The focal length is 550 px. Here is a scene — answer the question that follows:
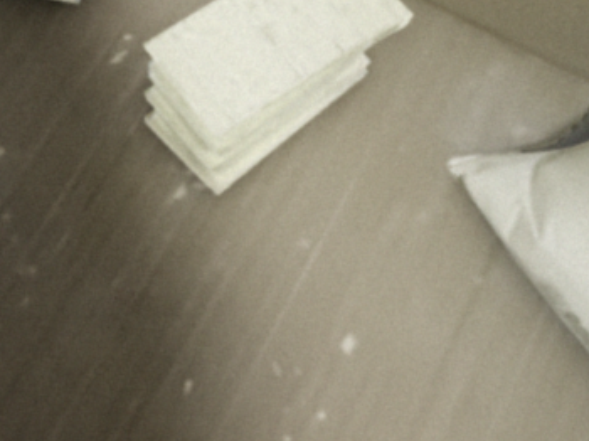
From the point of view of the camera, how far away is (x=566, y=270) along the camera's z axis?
238 mm

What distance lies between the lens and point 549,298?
0.250 meters

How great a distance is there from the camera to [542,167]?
0.254m

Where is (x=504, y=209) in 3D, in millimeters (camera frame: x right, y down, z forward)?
(79, -7, 254)

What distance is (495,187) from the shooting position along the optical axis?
258mm

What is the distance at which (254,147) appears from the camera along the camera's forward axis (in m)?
0.247

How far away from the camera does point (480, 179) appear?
0.262 meters

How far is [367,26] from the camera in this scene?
0.741 ft

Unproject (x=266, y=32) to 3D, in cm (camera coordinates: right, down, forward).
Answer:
(-1.3, -7.7, 21.8)

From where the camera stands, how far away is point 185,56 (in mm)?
210

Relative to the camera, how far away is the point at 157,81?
8.93 inches
